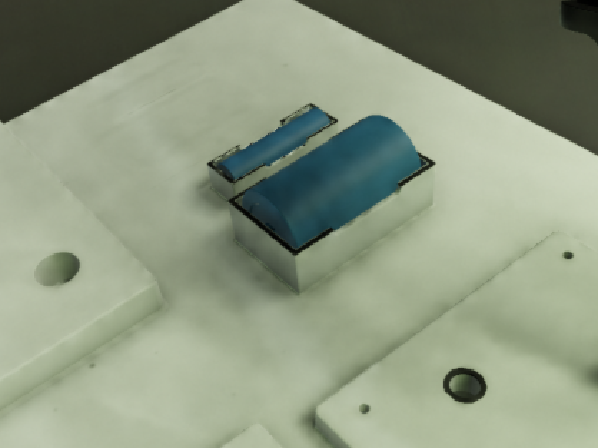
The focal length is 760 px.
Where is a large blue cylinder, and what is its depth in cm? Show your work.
Pixel: (295, 211)
Edge pixels: (266, 226), (408, 138)
Size in pixels = √((408 − 266)² + (226 − 138)²) = 167 px
Actual size ≈ 5.9 cm
Distance from the camera = focal length × actual size / size in pixels = 760 × 5.9 / 167 = 26.9 cm
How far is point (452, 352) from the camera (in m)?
0.23
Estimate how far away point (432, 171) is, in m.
0.27
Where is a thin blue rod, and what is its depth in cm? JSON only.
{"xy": [296, 132], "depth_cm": 30.4}
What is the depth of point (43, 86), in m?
0.39
